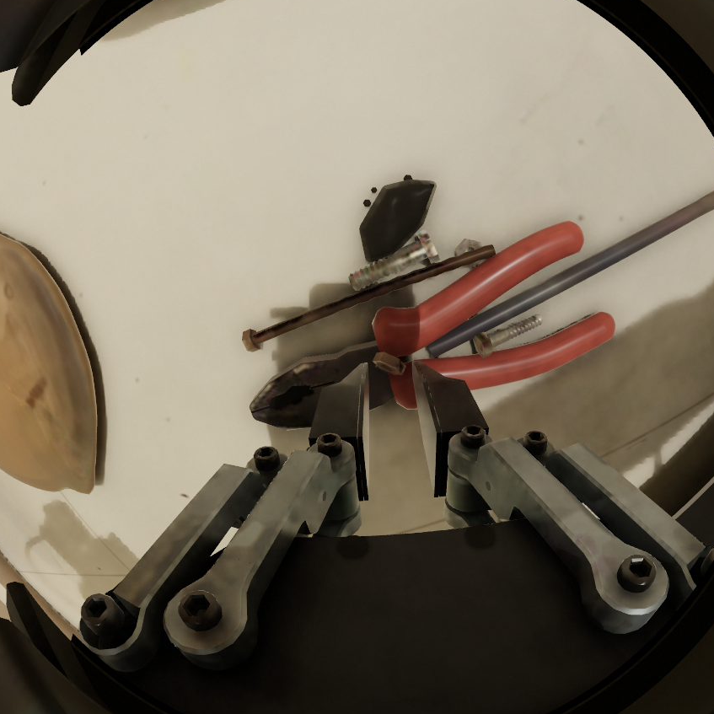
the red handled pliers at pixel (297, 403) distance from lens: 6.6 inches
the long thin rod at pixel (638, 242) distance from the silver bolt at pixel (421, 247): 4.1 inches
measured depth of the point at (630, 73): 4.2 inches
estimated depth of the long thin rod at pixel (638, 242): 5.2 inches
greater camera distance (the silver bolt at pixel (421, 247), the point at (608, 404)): the point at (608, 404)
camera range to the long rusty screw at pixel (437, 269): 5.6 inches
